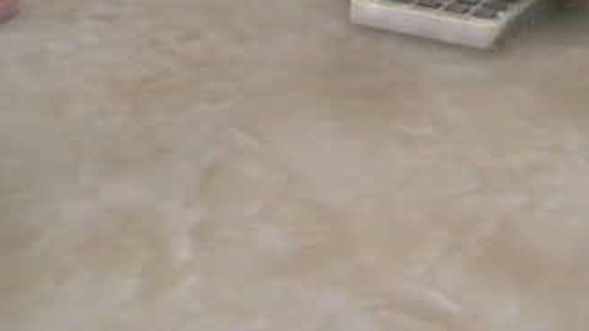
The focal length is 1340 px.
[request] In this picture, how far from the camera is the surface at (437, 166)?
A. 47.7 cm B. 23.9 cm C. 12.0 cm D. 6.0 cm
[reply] A
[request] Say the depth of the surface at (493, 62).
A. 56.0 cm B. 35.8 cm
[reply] A
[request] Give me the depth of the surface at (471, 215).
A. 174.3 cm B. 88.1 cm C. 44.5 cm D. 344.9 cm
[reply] C
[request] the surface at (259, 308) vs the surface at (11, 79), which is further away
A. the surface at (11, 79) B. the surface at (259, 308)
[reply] A
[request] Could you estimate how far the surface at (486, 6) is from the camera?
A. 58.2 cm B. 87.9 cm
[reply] A
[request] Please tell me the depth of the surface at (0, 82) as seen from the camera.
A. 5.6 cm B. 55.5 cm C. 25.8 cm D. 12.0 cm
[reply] B
